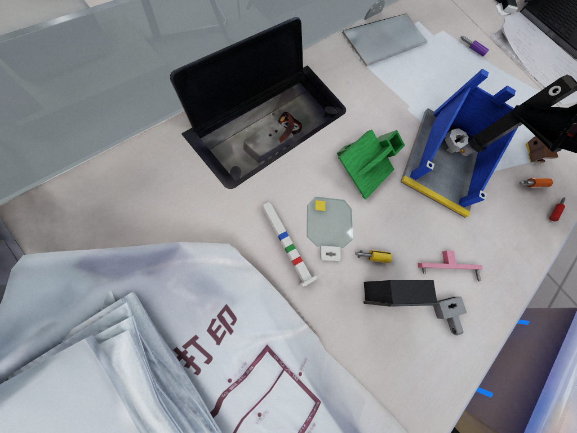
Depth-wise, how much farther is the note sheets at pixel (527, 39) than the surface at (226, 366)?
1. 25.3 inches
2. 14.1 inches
2
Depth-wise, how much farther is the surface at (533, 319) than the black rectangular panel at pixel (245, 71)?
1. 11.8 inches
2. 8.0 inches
1
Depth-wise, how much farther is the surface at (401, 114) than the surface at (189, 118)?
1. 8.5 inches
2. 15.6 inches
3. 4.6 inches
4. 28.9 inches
3
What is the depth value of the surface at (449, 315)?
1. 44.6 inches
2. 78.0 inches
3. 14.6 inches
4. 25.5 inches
3
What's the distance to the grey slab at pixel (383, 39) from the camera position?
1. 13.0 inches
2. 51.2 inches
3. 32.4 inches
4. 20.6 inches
4
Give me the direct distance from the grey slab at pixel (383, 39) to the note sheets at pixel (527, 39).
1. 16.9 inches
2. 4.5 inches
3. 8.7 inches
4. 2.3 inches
1
